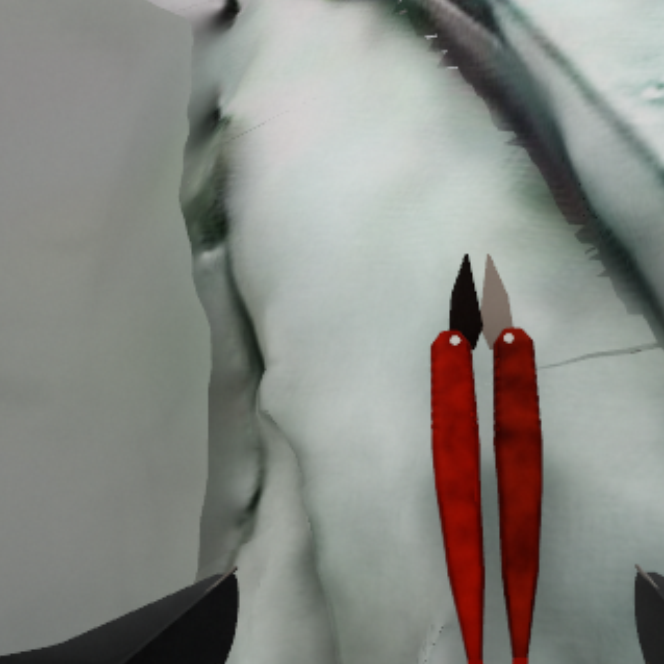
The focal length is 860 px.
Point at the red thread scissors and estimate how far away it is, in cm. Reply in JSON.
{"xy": [521, 515], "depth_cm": 19.5}
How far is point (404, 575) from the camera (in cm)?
21.0
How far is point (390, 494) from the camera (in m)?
0.22
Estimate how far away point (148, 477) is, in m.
0.25
